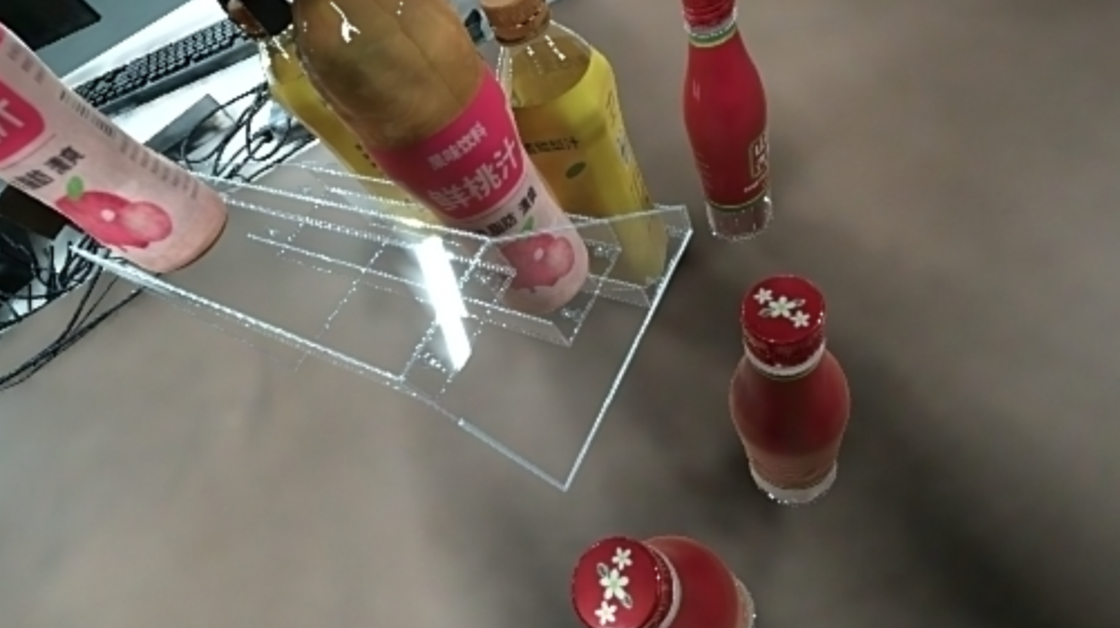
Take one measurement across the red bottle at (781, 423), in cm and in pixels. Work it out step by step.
Physical size ≈ 4.6 cm
Endpoints: (735, 426), (846, 420)
Apparent size = √((846 − 735)² + (426 − 420)²) = 111 px
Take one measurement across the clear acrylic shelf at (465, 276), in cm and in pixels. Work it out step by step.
Physical size ≈ 34.6 cm
Endpoints: (209, 163), (634, 352)
Apparent size = √((634 − 209)² + (352 − 163)²) = 465 px
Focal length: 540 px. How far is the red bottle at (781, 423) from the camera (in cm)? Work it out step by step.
Distance = focal length × physical size ÷ apparent size = 540 × 4.6 ÷ 111 = 22.4 cm
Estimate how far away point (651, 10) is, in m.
0.594
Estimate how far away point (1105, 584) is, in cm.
26.6
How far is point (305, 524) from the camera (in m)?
0.415
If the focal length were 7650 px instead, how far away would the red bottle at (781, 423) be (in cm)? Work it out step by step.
Distance = focal length × physical size ÷ apparent size = 7650 × 4.6 ÷ 111 = 317.0 cm
